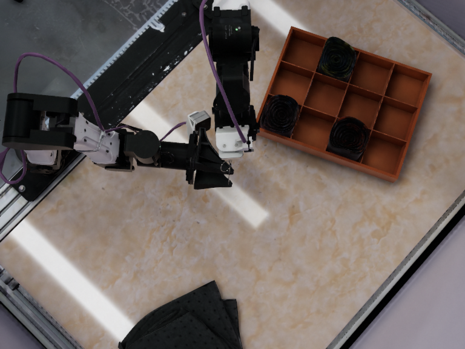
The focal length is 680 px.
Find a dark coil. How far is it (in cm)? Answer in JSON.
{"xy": [355, 141], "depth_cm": 153.9}
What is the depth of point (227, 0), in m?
1.164
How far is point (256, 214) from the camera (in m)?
1.570
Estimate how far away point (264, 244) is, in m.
1.555
